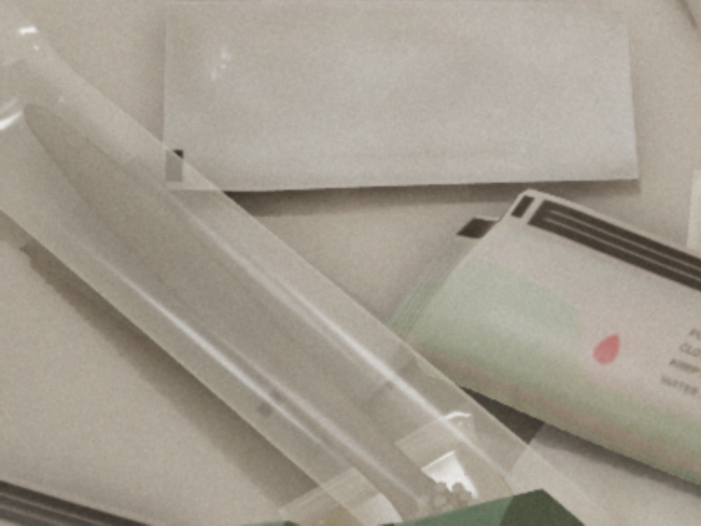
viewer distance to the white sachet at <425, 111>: 0.91 meters
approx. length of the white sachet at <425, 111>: 0.09 meters
